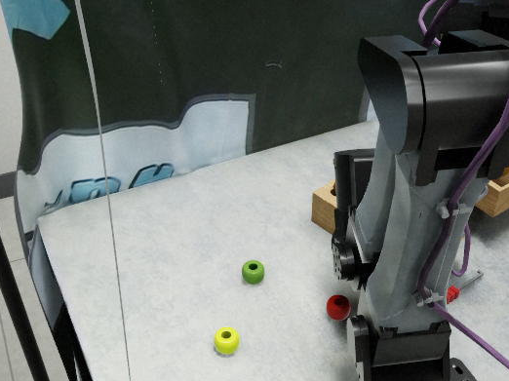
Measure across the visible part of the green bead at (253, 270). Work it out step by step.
Physical size ≈ 3.0 cm
Edges: (253, 260), (253, 284)
Size in pixels = 284 − 260 = 24 px
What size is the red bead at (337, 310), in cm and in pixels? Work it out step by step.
Physical size ≈ 3.1 cm
Edges: (337, 294), (337, 320)
Size in pixels = 320 − 294 = 26 px
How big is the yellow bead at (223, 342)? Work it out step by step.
Physical size ≈ 2.9 cm
Edges: (217, 349), (235, 331)
Size in pixels = √((235 − 217)² + (349 − 331)²) = 25 px
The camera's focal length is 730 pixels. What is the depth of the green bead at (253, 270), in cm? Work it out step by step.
Distance = focal length × physical size ÷ size in pixels = 730 × 3.0 ÷ 24 = 91.2 cm
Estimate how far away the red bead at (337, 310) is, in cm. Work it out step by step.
Distance = focal length × physical size ÷ size in pixels = 730 × 3.1 ÷ 26 = 87.0 cm
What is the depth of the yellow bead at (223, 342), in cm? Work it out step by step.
Distance = focal length × physical size ÷ size in pixels = 730 × 2.9 ÷ 25 = 84.7 cm
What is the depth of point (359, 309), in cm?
68.8
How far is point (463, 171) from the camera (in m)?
0.492
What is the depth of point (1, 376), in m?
1.695
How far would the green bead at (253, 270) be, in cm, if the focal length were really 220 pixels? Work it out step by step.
Distance = focal length × physical size ÷ size in pixels = 220 × 3.0 ÷ 24 = 27.5 cm
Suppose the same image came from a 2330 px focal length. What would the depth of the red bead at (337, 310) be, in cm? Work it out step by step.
Distance = focal length × physical size ÷ size in pixels = 2330 × 3.1 ÷ 26 = 277.8 cm
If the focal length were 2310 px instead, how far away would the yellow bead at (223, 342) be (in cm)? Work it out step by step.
Distance = focal length × physical size ÷ size in pixels = 2310 × 2.9 ÷ 25 = 268.0 cm
